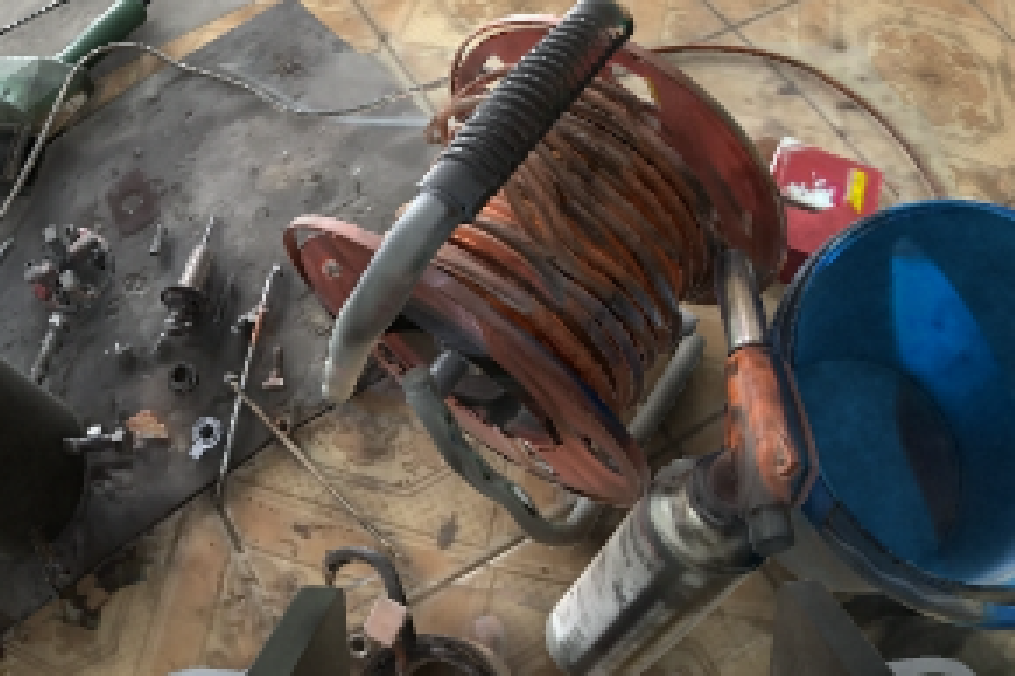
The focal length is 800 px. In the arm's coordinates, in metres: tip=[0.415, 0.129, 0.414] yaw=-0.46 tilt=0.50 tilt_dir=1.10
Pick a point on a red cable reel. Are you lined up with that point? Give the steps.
Red cable reel: at (530, 180)
Going straight down, the gripper lands at: (541, 655)
Offset right in the image ≈ -0.007 m
Offset up in the image ≈ 0.208 m
Image right, in the arm's axes = (cos(yaw), sin(yaw)) = (cos(-0.46), sin(-0.46)) = (0.896, -0.444)
Image up, in the arm's axes = (-sin(yaw), cos(yaw)) = (0.444, 0.896)
Move = offset right * image right + offset up * image up = -0.007 * (0.896, -0.444) + 0.208 * (0.444, 0.896) = (0.086, 0.189) m
Goal = tip + move = (0.415, 0.129) + (0.086, 0.189) = (0.501, 0.318) m
Distance to move = sqrt(0.086^2 + 0.189^2) = 0.208 m
Lined up (within 0.02 m)? 0.208 >= 0.02, so no
